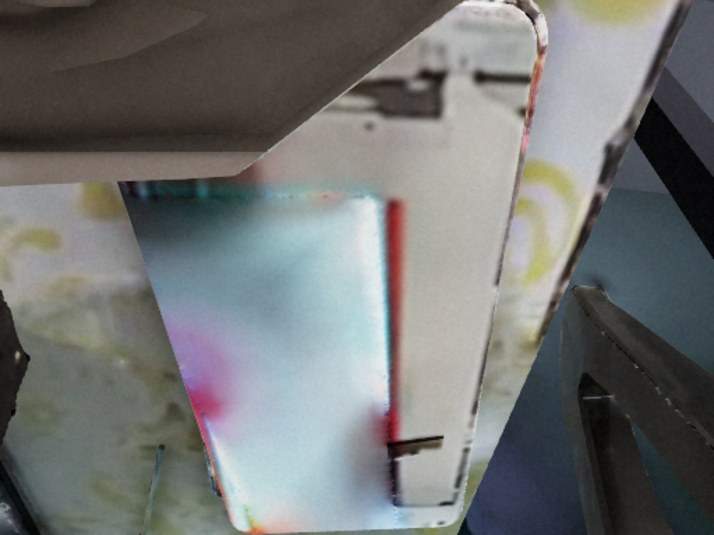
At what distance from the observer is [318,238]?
14.6 centimetres

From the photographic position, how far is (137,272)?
17.2cm

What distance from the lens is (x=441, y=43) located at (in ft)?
0.396

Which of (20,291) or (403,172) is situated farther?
(20,291)

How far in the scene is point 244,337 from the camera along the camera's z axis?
0.538 ft

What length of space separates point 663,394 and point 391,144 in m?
0.070

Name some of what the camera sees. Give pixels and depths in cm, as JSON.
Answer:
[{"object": "thin rod", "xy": [156, 466], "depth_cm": 21.7}]

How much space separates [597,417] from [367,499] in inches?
4.53

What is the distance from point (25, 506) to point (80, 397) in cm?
5.9

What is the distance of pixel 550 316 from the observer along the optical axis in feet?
0.605

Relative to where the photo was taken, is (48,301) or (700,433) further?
(48,301)

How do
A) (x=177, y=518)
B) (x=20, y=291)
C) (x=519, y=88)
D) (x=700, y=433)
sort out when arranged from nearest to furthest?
1. (x=700, y=433)
2. (x=519, y=88)
3. (x=20, y=291)
4. (x=177, y=518)

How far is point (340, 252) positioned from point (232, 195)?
0.084 feet

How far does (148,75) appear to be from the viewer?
0.024 meters

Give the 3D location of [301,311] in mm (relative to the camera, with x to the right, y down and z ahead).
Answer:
(-12, 10, 159)

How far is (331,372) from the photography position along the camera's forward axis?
0.172 metres

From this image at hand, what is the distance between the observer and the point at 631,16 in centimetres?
13.5

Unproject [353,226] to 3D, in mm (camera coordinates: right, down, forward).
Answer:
(-1, -8, 145)
